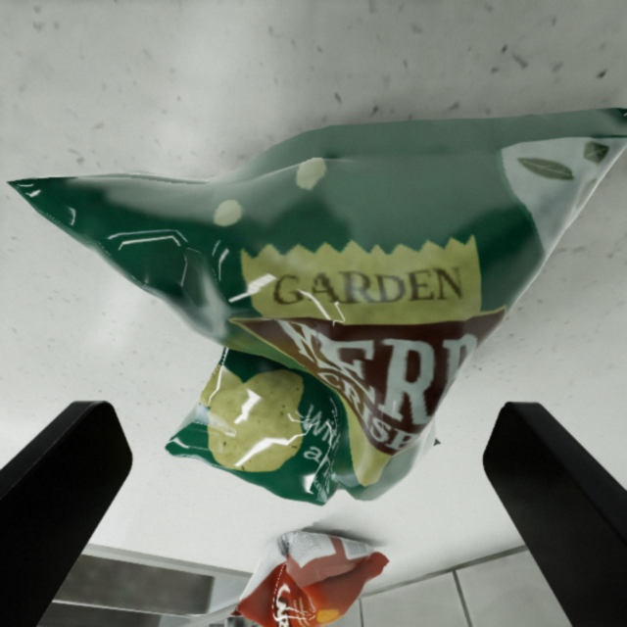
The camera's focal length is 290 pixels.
**Question:** Estimate the real-world distance between the spot at pixel column 618, row 333 and the spot at pixel column 193, row 148. Reply in plain English.
**Answer:** Taking depth into account, the spot at pixel column 618, row 333 and the spot at pixel column 193, row 148 are 22.1 cm apart.

**Question:** How much distance separates the camera from the red chip bag at column 283, row 582? Reply in plain English.
**Answer:** The distance from the camera to the red chip bag at column 283, row 582 is 30.7 cm.

**Question:** Tell me the distance from the viewpoint to the spot at pixel column 399, row 530. Reply in plain English.
**Answer:** The depth of the spot at pixel column 399, row 530 is 31.7 cm.

**Question:** How far does the spot at pixel column 193, row 148 lie from the point of view of this shot? Reply in plain English.
**Answer:** The camera is separated from the spot at pixel column 193, row 148 by 10.2 cm.

**Question:** For this image, determine the depth of the spot at pixel column 352, row 98. Reply in plain English.
**Answer:** The estimated depth of the spot at pixel column 352, row 98 from the camera is 9.3 cm.

**Question:** Q: distance between the spot at pixel column 256, row 104 and the red chip bag at column 283, row 582? Reply in plain English.
**Answer:** A straight line from the spot at pixel column 256, row 104 to the red chip bag at column 283, row 582 would be 41.7 cm long.

**Question:** how far away is the spot at pixel column 43, row 272 from the spot at pixel column 352, row 98
Reply in plain English.
**Answer:** The distance from the spot at pixel column 352, row 98 to the spot at pixel column 43, row 272 is 15.1 cm.

